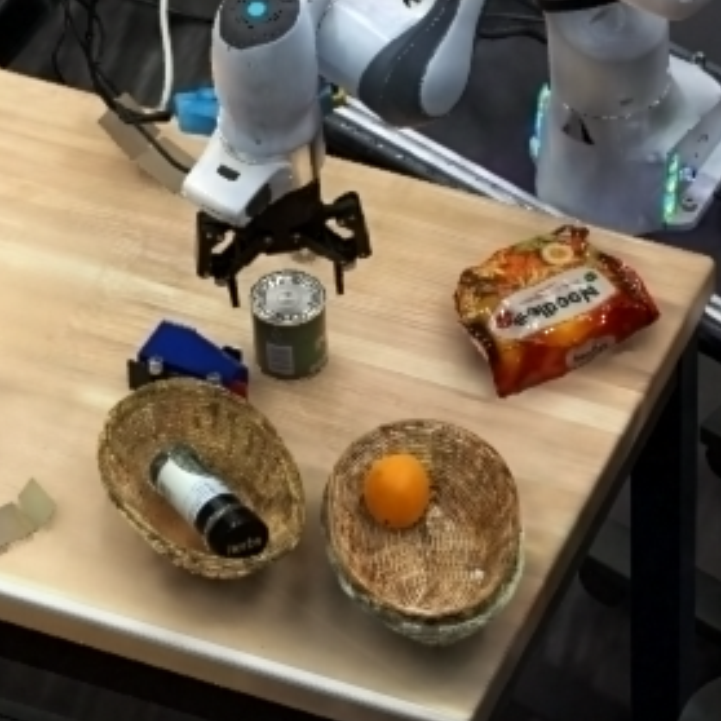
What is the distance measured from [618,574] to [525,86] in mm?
833

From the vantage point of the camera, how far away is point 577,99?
4681 mm

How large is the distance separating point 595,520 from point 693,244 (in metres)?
0.370

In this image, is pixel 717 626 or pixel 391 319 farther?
pixel 717 626

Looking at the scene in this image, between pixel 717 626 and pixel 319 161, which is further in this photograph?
pixel 717 626

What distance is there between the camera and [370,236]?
15.250 ft

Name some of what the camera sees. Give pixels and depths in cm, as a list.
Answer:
- orange fruit [401, 494]: 432.9 cm
- can [290, 308]: 448.3 cm

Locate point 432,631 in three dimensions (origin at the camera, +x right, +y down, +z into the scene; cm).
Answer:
(6.0, 22.3, 423.6)

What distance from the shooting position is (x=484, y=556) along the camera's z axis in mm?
4333

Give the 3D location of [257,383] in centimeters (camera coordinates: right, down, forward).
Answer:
(-9.1, 2.0, 452.3)

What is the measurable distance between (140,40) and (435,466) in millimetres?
2069

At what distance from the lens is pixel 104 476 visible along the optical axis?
436.8 centimetres

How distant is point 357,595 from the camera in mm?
4264

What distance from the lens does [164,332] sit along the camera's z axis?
450.2 centimetres

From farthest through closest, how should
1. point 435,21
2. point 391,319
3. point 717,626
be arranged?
point 717,626 → point 391,319 → point 435,21

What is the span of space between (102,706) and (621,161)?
1160mm

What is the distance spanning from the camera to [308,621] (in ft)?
14.188

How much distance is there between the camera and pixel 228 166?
4.320 meters
